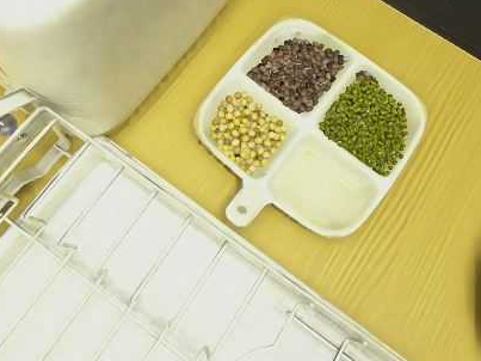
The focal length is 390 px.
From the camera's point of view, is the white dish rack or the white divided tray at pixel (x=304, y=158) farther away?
The white divided tray is deeper.
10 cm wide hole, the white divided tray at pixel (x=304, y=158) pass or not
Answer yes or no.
No
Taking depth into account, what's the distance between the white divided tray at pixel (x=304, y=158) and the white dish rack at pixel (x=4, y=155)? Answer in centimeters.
They're about 23.5 cm apart.
